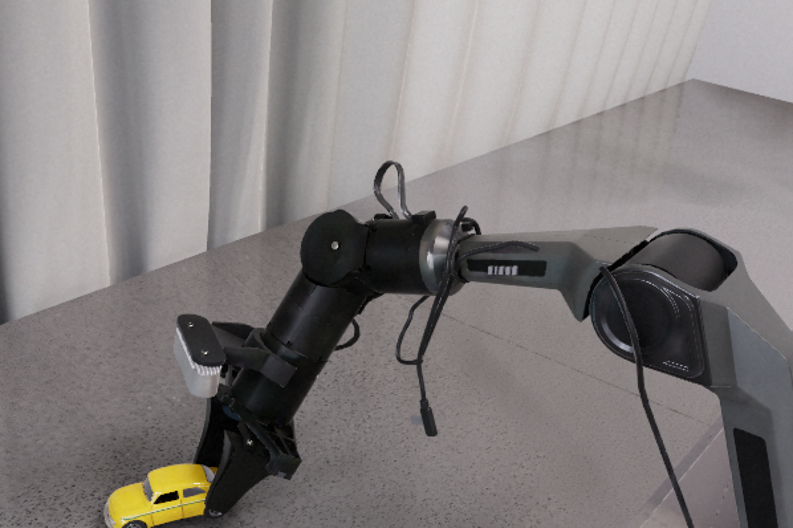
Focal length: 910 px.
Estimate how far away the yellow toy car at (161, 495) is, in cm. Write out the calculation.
Real size ≈ 4.5 cm
Opposite edges: (155, 469), (168, 523)
Size in the image = √((168 − 155)² + (523 − 469)²) = 56 px
Distance from the camera = focal length × real size / size in the image = 910 × 4.5 / 56 = 73.1 cm
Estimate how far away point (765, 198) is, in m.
1.682
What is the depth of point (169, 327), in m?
1.033
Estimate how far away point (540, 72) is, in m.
1.792
